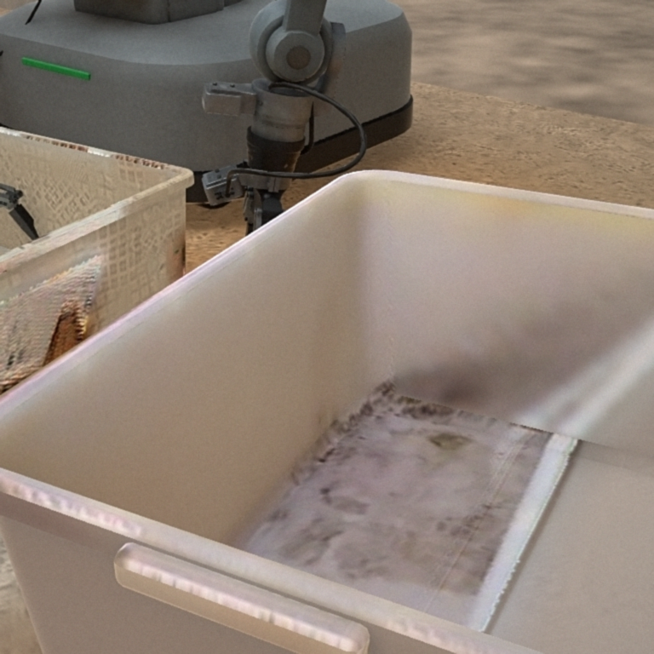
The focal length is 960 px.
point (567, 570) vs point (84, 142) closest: Point (567, 570).
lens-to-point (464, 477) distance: 878 millimeters.
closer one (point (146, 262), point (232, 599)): Point (232, 599).
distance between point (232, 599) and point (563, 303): 539 millimeters.
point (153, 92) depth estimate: 1301 millimeters.
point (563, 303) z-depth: 867 millimeters.
